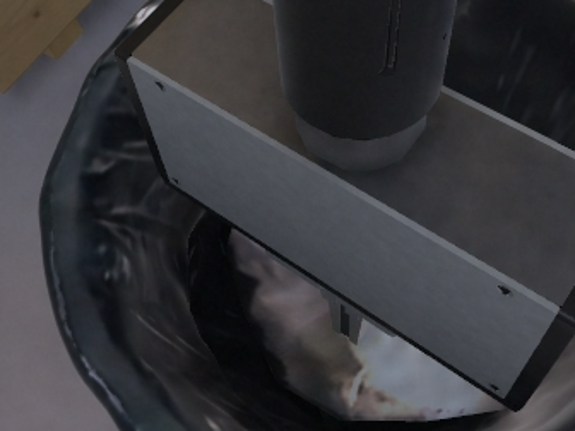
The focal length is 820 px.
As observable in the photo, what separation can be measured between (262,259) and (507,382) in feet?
0.588

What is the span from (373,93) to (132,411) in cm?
14.3

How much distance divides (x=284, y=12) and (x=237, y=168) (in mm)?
90

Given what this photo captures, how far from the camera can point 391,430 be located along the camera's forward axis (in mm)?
441

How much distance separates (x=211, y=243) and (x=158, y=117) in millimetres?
205

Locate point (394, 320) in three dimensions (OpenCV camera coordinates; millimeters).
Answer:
(35, 34, 278)

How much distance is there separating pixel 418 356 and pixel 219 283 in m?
0.136

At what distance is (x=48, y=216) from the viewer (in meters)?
0.304

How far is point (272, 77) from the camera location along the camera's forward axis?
9.46 inches

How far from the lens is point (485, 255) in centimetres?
21.1

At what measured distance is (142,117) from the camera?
277 mm

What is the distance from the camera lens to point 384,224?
225mm

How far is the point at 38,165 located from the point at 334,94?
0.461 m

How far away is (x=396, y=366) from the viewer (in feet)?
1.255

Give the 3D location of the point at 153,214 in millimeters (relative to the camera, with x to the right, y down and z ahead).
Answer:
(-60, 0, 367)

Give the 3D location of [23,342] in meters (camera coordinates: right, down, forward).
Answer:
(-0.180, 0.086, 0.558)

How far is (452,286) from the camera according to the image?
22.8 cm

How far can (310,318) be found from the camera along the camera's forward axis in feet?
1.301
